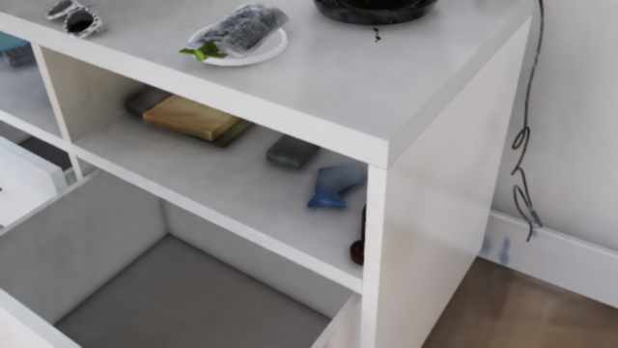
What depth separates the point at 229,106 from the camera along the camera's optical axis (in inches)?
24.27

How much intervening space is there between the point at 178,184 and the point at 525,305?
2.346 feet

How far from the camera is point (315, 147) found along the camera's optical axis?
830 mm

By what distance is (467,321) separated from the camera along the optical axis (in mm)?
1073

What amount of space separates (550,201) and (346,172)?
0.481m

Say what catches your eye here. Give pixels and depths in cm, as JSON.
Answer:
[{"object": "plant saucer", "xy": [360, 18], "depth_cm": 71.3}, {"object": "sachet", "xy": [247, 30], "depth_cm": 66.1}]

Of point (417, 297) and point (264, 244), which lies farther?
point (417, 297)

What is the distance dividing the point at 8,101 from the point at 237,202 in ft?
1.674

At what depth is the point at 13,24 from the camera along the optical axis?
31.12 inches

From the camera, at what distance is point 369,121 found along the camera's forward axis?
0.541 m

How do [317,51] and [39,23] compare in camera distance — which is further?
[39,23]

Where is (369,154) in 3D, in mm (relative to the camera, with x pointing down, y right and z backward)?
(-19, 57, -536)

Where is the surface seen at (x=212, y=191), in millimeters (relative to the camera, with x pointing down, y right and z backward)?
(24, -131, -775)

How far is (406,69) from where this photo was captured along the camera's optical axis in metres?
0.624

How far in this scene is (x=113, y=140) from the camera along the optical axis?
88.2 centimetres

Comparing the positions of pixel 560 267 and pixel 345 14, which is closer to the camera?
pixel 345 14

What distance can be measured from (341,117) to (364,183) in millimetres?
248

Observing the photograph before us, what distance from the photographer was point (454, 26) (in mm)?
712
